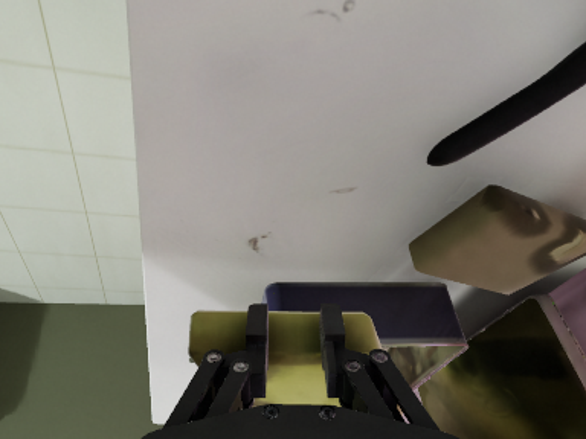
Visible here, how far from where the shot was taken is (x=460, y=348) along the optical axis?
12.83 inches

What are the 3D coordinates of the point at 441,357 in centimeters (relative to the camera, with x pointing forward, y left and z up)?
(34.9, -11.3, -10.6)

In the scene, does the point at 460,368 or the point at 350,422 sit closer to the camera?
the point at 350,422

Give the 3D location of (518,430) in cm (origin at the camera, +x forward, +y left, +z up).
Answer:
(37.6, -18.3, -17.2)

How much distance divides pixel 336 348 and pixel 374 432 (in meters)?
0.039

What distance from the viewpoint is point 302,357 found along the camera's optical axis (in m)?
0.175

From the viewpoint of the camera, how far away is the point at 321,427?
124mm

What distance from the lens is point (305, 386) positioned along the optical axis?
19.4 cm

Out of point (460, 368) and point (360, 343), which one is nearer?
point (360, 343)

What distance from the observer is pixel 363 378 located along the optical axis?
14.4cm

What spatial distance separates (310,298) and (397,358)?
0.164m

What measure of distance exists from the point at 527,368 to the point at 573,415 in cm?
4.6

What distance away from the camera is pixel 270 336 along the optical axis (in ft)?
0.586

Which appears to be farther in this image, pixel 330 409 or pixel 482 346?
pixel 482 346

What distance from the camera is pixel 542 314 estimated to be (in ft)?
1.151

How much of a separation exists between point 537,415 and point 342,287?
0.186 m

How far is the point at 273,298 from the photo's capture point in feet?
1.018

